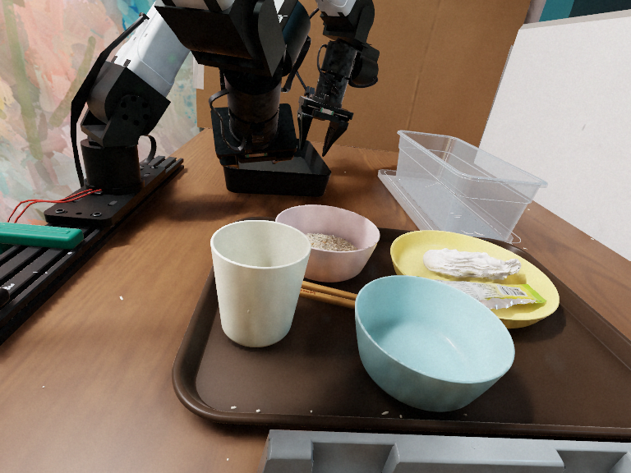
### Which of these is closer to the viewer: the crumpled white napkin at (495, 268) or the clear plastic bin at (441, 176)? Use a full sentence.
Comparing the crumpled white napkin at (495, 268) with the clear plastic bin at (441, 176), the nearer to the camera is the crumpled white napkin.

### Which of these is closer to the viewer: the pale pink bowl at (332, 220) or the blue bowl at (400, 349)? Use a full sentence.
Comparing the pale pink bowl at (332, 220) with the blue bowl at (400, 349), the nearer to the camera is the blue bowl.

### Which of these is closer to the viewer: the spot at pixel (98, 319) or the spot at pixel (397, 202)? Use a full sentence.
Comparing the spot at pixel (98, 319) with the spot at pixel (397, 202), the nearer to the camera is the spot at pixel (98, 319).

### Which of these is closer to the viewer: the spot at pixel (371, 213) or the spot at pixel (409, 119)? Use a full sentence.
Comparing the spot at pixel (371, 213) with the spot at pixel (409, 119), the nearer to the camera is the spot at pixel (371, 213).

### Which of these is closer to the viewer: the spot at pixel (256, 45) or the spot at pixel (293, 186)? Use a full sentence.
Comparing the spot at pixel (256, 45) with the spot at pixel (293, 186), the nearer to the camera is the spot at pixel (256, 45).

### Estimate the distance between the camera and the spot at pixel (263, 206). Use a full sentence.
The spot at pixel (263, 206) lies at roughly 552 millimeters from the camera.

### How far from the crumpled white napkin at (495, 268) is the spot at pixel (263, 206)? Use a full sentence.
The distance from the spot at pixel (263, 206) to the crumpled white napkin at (495, 268) is 338 millimeters.

